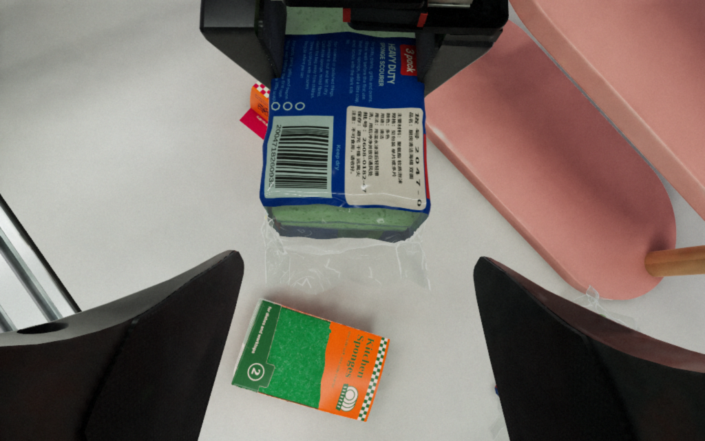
Q: Figure out the distance from the fingertips to the spot at (345, 74). (Unit: inches) Round it. Tell me briefly.
A: I estimate 4 inches.
Q: Q: lateral offset of the spot at (322, 352) from the end effector's fingertips. (Unit: inches) Round it. Tell me briefly.
A: For the spot at (322, 352): 1 inch to the left.
Q: Along the gripper's pointing direction, would the spot at (599, 260) lie beyond a 4.7 inches advance?
A: Yes.
